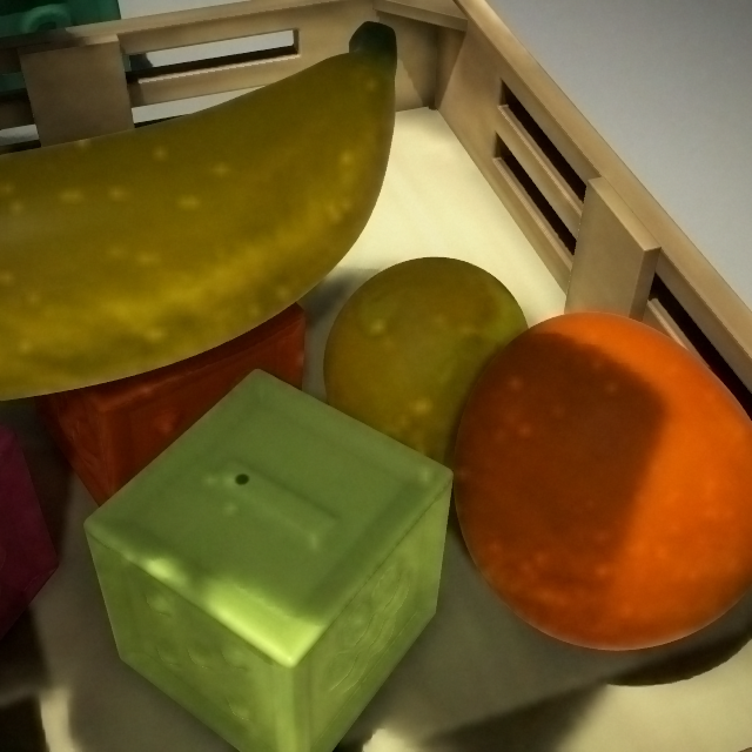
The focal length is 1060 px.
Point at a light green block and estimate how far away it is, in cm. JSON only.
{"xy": [323, 556], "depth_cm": 20.3}
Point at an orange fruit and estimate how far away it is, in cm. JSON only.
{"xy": [645, 514], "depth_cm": 20.2}
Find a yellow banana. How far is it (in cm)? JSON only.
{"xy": [208, 228], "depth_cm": 17.4}
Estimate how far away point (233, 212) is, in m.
0.176
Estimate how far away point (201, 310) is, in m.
0.177
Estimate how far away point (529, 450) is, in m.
0.210
